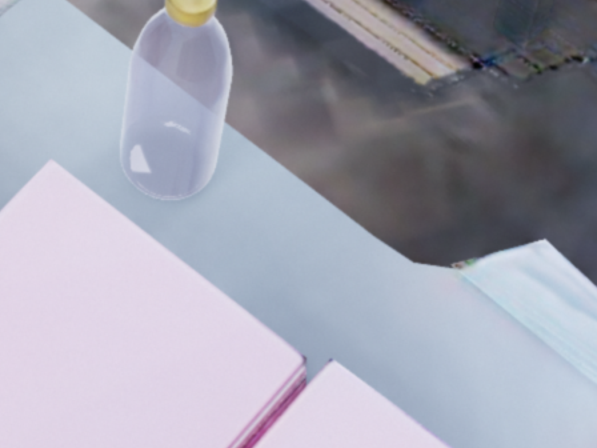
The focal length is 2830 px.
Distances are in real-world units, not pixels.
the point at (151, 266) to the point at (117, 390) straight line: 0.07 metres
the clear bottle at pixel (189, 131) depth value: 1.71 metres
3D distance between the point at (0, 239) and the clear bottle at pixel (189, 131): 0.38 metres
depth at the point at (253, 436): 1.32 metres
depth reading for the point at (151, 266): 1.34 metres
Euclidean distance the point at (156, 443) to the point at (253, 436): 0.05 metres
